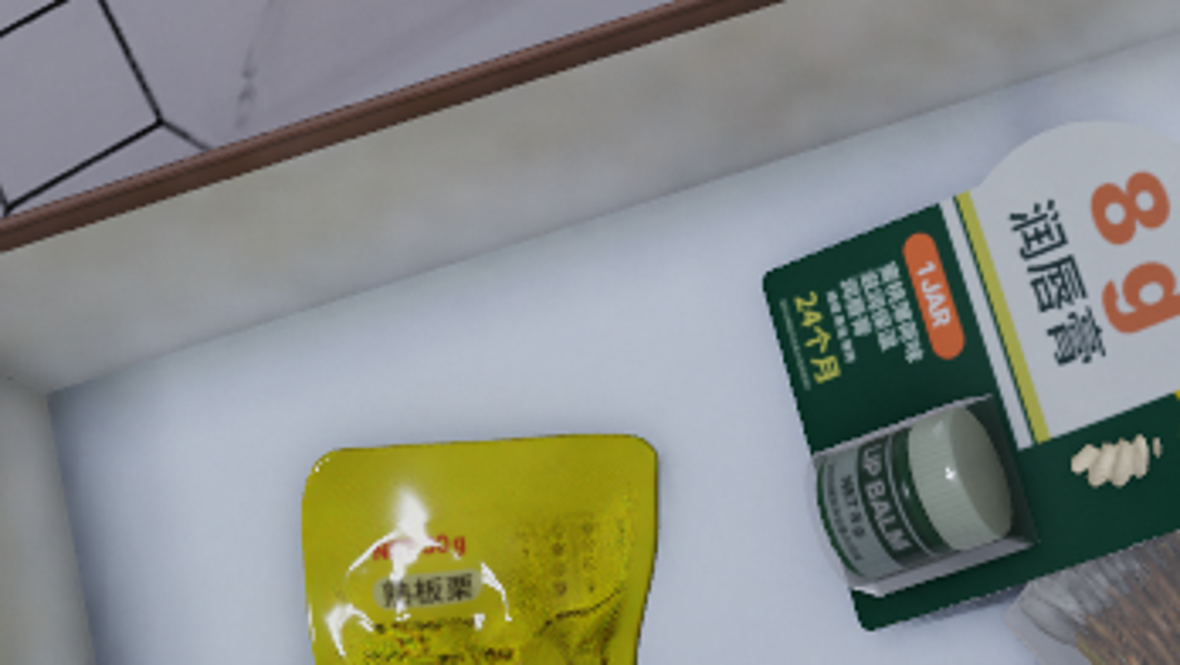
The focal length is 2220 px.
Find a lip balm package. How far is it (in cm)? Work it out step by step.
Pixel: (1086, 262)
Edge pixels: (967, 190), (1090, 559)
Span in pixels = √((1090 - 967)² + (559 - 190)²) = 389 px
True span ≈ 8.7 cm
Depth = focal length × true span / span in pixels = 2220 × 8.7 / 389 = 49.7 cm
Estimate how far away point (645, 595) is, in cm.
51.5
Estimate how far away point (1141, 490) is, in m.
0.48
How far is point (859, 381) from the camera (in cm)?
51.9
